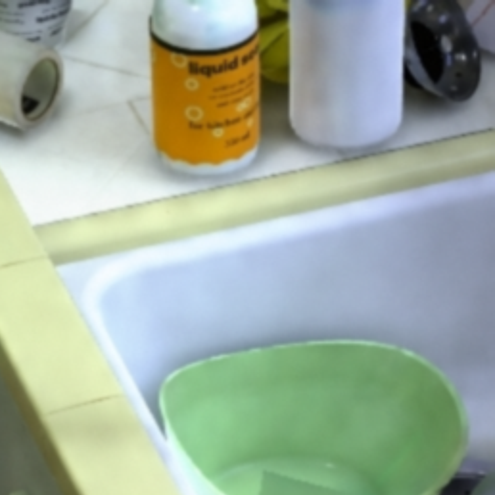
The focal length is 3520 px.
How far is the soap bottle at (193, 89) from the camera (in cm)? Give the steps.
Physical span ≈ 6.9 cm
Opposite edges: (152, 89), (259, 89)
Span in pixels = 259 − 152 = 107 px
Depth = focal length × physical span ÷ span in pixels = 3520 × 6.9 ÷ 107 = 227.0 cm
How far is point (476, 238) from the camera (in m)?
2.325
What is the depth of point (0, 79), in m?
2.326
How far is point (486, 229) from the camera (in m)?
2.323
